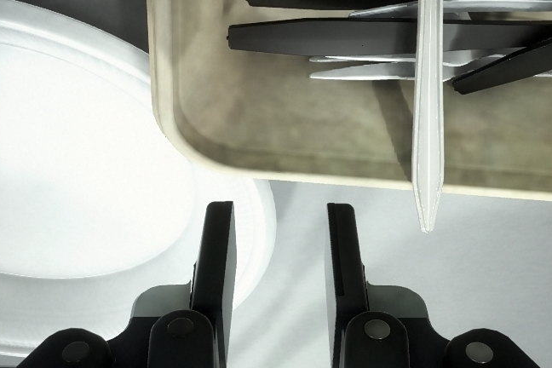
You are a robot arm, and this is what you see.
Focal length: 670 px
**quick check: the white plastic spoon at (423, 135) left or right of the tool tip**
right

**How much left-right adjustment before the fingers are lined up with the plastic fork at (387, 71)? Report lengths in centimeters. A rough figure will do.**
3 right

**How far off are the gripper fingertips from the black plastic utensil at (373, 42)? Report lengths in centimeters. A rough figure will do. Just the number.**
7

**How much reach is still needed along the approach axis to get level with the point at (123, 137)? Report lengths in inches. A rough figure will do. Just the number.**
4

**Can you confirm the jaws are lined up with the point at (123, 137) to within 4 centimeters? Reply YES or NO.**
NO

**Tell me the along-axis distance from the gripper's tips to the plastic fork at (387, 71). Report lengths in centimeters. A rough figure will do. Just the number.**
7

